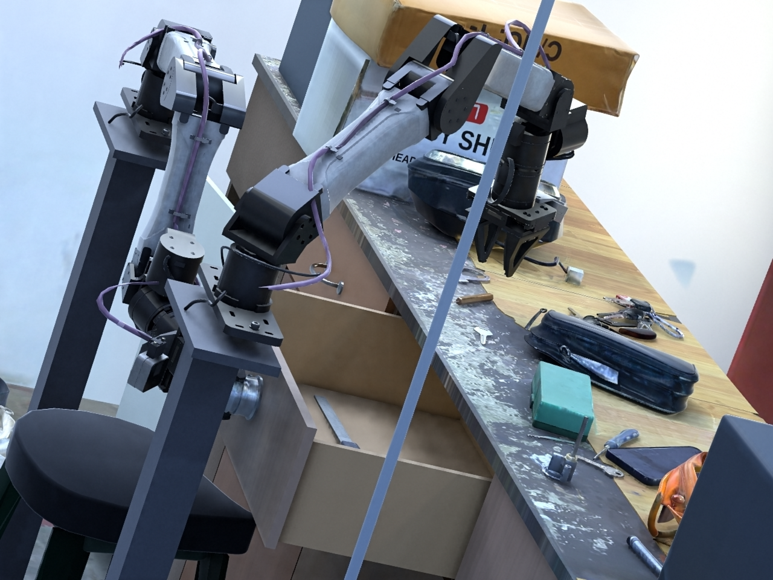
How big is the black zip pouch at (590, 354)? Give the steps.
Actual size ≈ 21.6 cm
Edge pixels: (530, 330), (690, 394)
Size in pixels = √((690 − 530)² + (394 − 330)²) = 172 px
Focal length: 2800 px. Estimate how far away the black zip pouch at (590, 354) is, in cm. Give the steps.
Depth = focal length × actual size / size in pixels = 2800 × 21.6 / 172 = 351.6 cm
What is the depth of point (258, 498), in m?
3.200
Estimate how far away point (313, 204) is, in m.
3.150
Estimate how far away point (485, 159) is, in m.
3.988
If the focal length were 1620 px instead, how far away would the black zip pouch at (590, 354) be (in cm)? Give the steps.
Depth = focal length × actual size / size in pixels = 1620 × 21.6 / 172 = 203.4 cm
